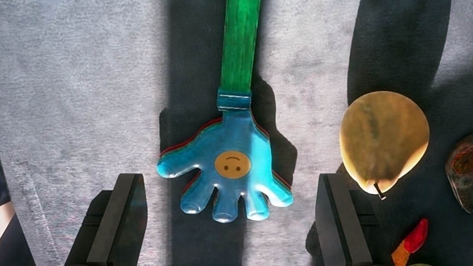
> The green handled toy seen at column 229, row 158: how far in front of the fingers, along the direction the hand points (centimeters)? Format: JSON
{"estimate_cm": 21.2}
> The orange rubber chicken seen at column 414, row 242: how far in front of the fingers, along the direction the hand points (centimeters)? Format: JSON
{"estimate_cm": 21.4}
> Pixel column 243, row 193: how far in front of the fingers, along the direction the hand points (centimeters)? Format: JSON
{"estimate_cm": 21.4}
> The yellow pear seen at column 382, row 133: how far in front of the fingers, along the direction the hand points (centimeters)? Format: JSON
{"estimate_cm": 16.8}
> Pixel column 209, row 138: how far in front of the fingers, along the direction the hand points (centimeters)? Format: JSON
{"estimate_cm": 21.2}
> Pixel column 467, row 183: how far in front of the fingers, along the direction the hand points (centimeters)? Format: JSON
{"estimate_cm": 21.4}
